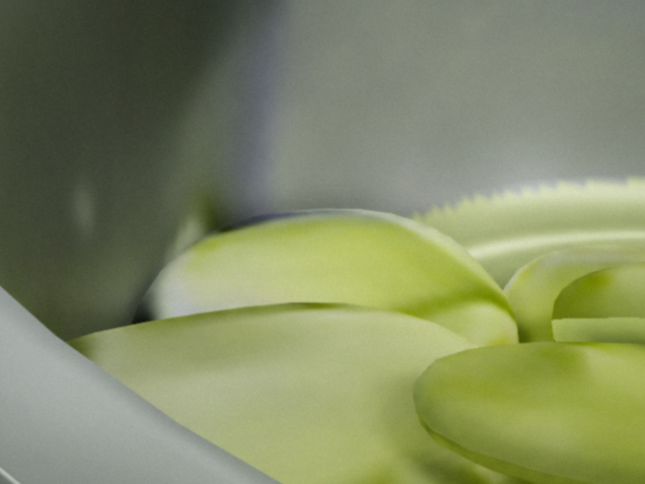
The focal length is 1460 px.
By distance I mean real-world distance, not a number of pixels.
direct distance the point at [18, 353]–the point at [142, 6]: 20.8 cm.
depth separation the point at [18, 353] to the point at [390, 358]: 15.2 cm.
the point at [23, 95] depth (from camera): 28.6 cm.
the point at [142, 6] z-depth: 33.0 cm.
